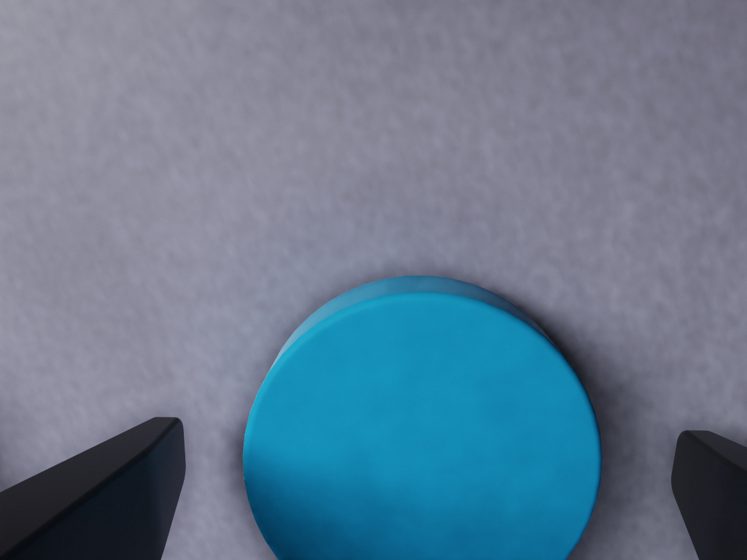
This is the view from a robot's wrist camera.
In the photo, the point at (712, 11) is found to the right of the gripper.
The side of the gripper that the point at (312, 65) is on is the left.
To point right at the point at (384, 203), I need to shift 1 cm left and 4 cm up.
Per the wrist feed, pointing the jaws at the point at (312, 65) needs a move up.
